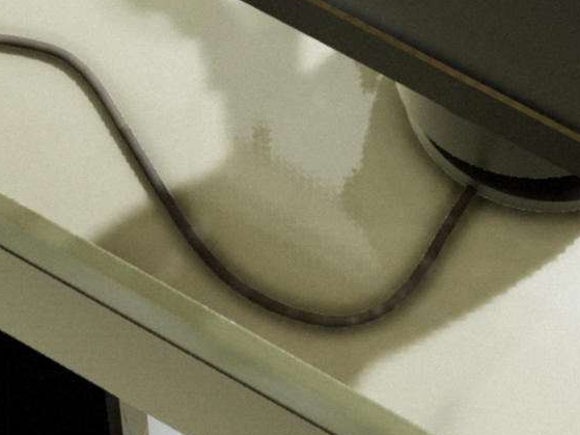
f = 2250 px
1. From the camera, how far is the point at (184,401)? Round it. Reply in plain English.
Roughly 39 inches.
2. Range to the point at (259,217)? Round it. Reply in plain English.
42 inches.
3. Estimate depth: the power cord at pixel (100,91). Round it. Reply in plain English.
It's 43 inches away.
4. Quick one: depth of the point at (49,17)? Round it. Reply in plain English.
Estimated at 44 inches.
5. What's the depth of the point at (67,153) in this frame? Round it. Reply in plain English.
I'd estimate 43 inches.
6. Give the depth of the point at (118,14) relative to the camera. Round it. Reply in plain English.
The depth is 44 inches.
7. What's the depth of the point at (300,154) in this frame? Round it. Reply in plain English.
That's 43 inches.
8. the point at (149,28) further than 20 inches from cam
Yes.
